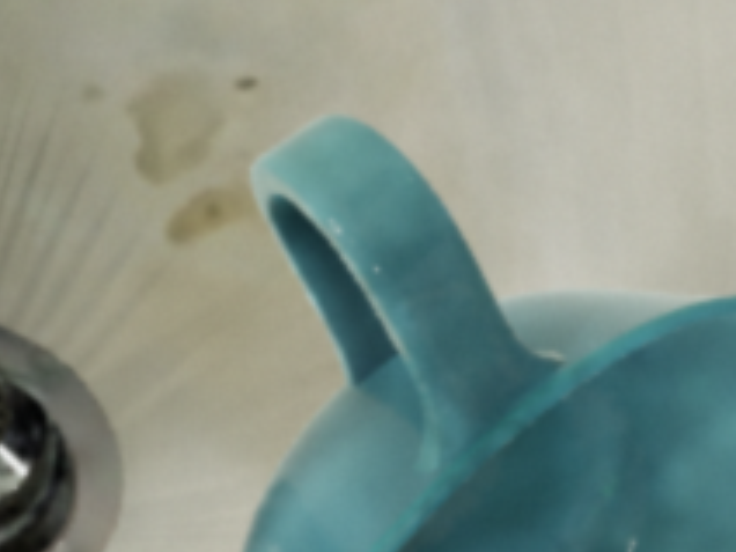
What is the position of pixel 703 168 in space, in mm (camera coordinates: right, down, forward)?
(89, -25, 185)

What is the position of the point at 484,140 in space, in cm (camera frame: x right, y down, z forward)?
(3.6, -4.1, 22.9)

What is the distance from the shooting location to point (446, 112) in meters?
0.222

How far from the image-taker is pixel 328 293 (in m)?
0.089

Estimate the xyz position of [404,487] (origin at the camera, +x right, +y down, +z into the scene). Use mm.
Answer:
(4, 20, 69)

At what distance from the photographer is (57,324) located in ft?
0.633

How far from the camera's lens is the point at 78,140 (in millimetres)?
180

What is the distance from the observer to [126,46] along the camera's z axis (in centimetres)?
17.8

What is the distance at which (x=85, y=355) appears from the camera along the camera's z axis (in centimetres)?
19.9

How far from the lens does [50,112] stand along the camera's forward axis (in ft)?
0.574

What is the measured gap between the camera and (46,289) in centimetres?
18.9

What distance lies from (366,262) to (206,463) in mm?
181

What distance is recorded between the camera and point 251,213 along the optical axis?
206mm

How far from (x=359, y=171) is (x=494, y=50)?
0.168 meters
